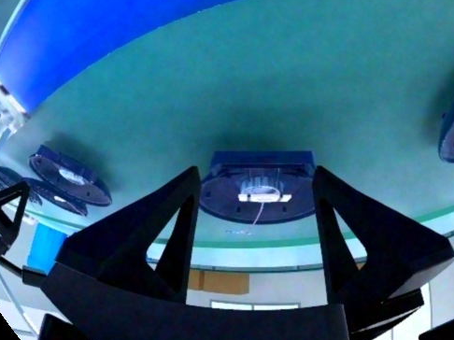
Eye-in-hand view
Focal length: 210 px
Determine the left-right offset of the spot at x=418, y=219 from the fingertips. Use m.
0.329 m to the right
would 0.15 m of forward travel leave the gripper short of the spot at x=418, y=219
no
Tell me the sideways distance I'd have to cover to line up with the spot at x=299, y=209. Use m.
0.039 m to the right
What forward advance puts the fingertips level with the spot at x=59, y=175 in m?
0.038 m
How far in front of the tool tip does the spot at x=299, y=209 sit along the approach axis, ignoring sideways offset in m?
0.040 m
